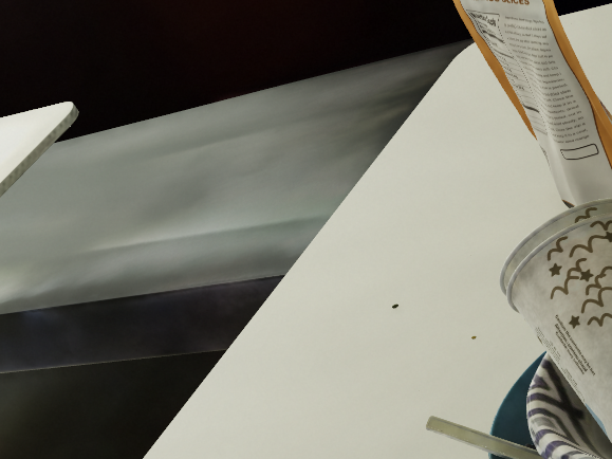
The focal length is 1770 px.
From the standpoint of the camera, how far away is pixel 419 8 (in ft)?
7.94

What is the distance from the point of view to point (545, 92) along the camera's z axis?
1226 mm

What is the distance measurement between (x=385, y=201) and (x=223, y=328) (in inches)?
31.81

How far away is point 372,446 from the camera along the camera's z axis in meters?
1.18

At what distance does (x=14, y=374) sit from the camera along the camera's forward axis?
2684 millimetres

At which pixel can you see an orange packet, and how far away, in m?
(529, 49), 1.220 m

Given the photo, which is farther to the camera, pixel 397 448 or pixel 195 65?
pixel 195 65

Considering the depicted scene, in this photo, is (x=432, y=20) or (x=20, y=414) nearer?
(x=432, y=20)

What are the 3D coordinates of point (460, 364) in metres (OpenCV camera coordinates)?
(0.106, 0.092, 1.213)

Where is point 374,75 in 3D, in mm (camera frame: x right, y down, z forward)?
(96, -214, 2470)

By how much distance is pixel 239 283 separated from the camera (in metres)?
2.19

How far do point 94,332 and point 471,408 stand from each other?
1328 mm

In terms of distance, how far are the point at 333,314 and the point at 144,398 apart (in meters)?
1.22

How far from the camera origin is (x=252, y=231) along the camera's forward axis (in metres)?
2.27

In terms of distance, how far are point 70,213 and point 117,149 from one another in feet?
0.56

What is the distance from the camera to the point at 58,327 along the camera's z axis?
2.46 m

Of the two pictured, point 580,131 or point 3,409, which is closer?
point 580,131

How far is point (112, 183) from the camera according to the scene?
267.6 centimetres
